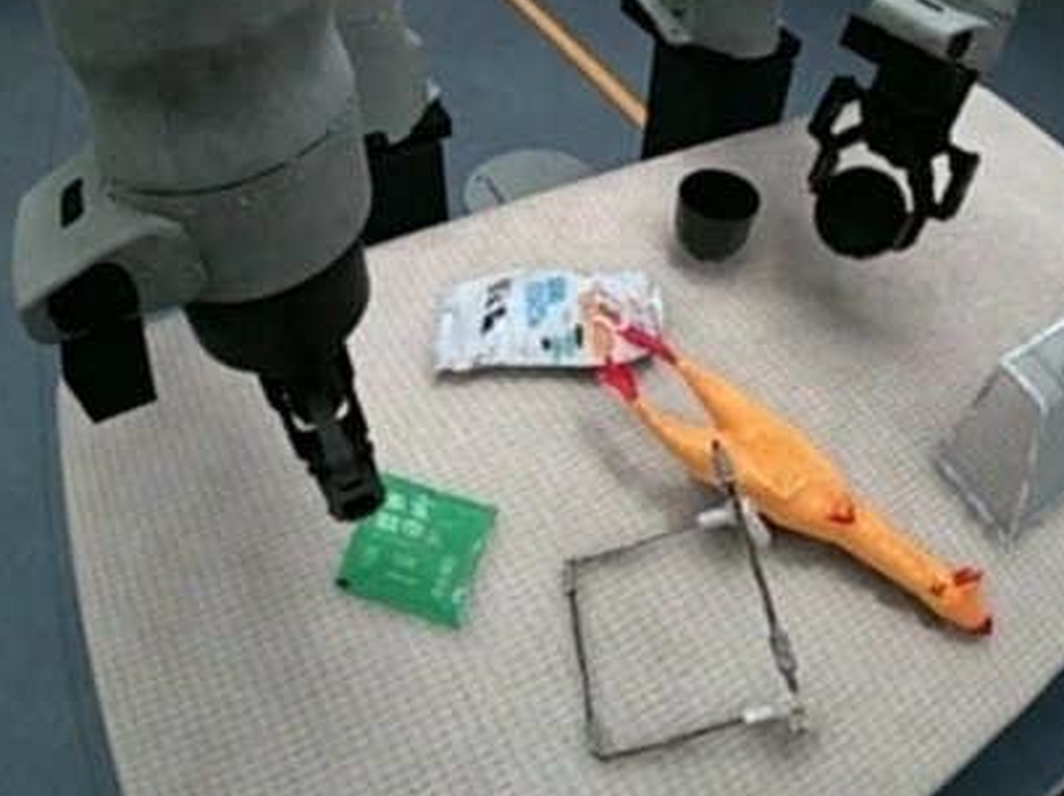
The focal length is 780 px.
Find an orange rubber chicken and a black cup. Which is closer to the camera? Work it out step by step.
Orange rubber chicken: at (792, 461), depth ≈ 50.4 cm
Black cup: at (729, 214), depth ≈ 73.5 cm
Depths: 50.4 < 73.5
Answer: orange rubber chicken
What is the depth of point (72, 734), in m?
0.96
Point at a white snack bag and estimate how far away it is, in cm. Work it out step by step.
Position in the image: (571, 311)
Opposite edges: (439, 322), (661, 312)
Size in the image = √((661 − 439)² + (322 − 312)²) = 222 px
Actual size ≈ 18.3 cm
Depth = focal length × actual size ÷ size in the image = 780 × 18.3 ÷ 222 = 64.3 cm
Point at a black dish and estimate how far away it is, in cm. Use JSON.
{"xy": [847, 229], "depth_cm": 63.9}
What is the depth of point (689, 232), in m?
0.69
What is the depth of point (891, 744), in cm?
42.6
